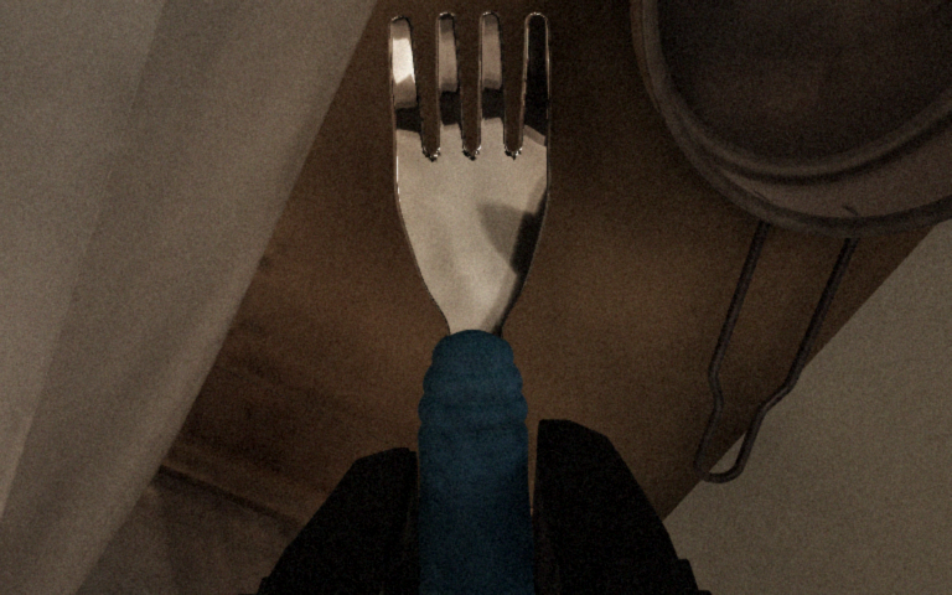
Distance and direction, both horizontal and vertical, from the gripper's aim to the round metal container at pixel (833, 154)?
=> Approximately 3.4 inches to the right and 2.0 inches up.
If I'm looking through this camera, how far away is the round metal container at pixel (833, 154)?
=> Looks like 5.8 inches.
